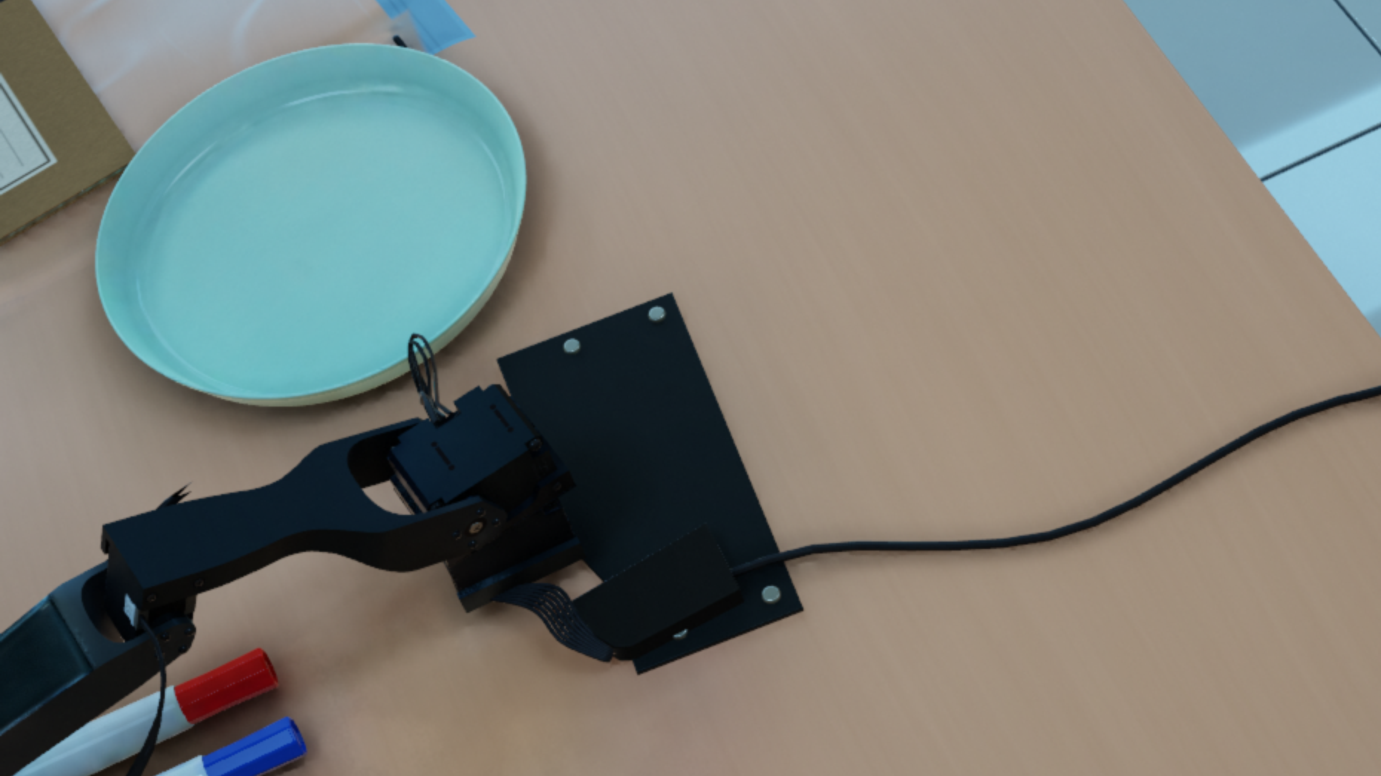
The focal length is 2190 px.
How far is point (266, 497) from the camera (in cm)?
71.9
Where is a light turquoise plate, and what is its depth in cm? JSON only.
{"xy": [293, 202], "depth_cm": 92.9}
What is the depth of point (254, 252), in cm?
91.7
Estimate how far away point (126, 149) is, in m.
0.957
